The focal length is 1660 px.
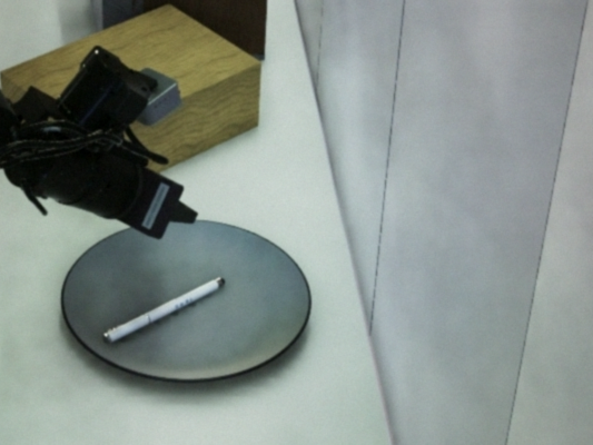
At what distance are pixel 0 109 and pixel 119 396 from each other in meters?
0.290

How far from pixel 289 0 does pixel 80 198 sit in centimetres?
67.8

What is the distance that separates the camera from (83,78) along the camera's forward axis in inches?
51.60

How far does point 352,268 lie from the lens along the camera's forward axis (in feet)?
5.160

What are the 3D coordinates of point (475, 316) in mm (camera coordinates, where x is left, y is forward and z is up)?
(-117, 1084, -61)

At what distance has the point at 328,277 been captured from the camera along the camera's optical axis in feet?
5.119

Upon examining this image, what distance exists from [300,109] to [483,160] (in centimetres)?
74.6

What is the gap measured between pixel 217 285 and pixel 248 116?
0.268m

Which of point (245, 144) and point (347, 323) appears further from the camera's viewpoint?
point (245, 144)

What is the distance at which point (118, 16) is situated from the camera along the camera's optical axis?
5.853 ft

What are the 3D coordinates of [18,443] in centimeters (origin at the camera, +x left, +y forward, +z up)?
(22.9, 136.9, -18.2)

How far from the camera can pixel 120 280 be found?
1529 mm

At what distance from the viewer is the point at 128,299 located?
1511mm

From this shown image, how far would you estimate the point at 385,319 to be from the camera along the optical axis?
4.648 feet

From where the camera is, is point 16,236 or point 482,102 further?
point 16,236

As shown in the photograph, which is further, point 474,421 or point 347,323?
point 347,323

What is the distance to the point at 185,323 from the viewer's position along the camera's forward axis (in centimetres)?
149.0
